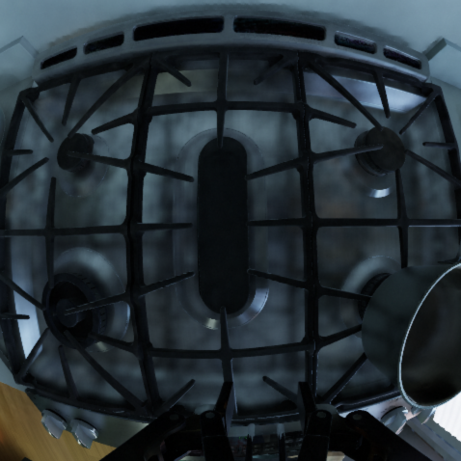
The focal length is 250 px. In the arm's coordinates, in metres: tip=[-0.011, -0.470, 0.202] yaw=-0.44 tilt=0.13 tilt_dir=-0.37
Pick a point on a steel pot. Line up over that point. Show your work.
Steel pot: pixel (439, 342)
Spot straight below the gripper: (249, 318)
Offset right in the picture ≈ 0.270 m
Offset up in the picture ≈ -0.044 m
Picture right, in the arm's axes = (cos(yaw), sin(yaw)) = (cos(-0.44), sin(-0.44)) = (0.905, -0.426)
Picture up, in the arm's axes = (-sin(yaw), cos(yaw)) = (0.426, 0.905)
Move = offset right * picture right + offset up * picture up = 0.270 * (0.905, -0.426) + (-0.044) * (0.426, 0.905) = (0.226, -0.155) m
Target = tip + move = (-0.011, -0.470) + (0.226, -0.155) = (0.215, -0.625) m
Distance to move = sqrt(0.226^2 + (-0.155)^2) = 0.274 m
Lined up before moving (within 0.02 m)? 0.274 >= 0.02, so no
